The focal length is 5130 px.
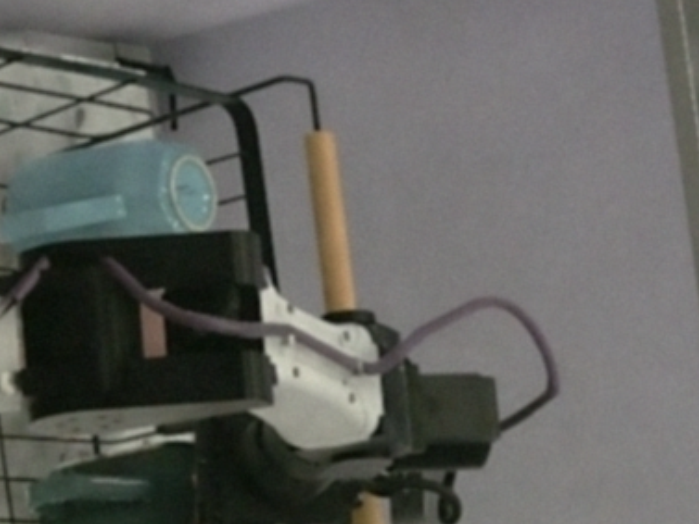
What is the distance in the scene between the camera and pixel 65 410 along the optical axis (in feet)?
8.54

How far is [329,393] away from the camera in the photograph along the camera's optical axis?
273.2 cm

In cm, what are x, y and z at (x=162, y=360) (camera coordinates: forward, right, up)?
(261.2, -9.5, -5.0)

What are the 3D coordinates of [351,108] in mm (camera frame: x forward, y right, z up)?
(3276, 1, 98)

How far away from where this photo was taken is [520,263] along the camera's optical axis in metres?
3.20

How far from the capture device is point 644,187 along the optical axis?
3158 millimetres

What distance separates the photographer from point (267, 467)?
293.6 centimetres

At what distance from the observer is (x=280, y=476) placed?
293.3cm

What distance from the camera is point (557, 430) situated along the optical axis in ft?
10.43

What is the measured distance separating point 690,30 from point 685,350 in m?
1.24

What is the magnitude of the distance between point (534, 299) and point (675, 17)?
1297 millimetres

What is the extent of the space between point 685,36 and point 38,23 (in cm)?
140.7

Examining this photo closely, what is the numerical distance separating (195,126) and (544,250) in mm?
278

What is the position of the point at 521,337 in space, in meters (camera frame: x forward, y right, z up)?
(3.197, 0.107, -0.047)

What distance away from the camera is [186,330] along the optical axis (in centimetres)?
265.8

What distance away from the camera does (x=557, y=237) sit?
3.19m
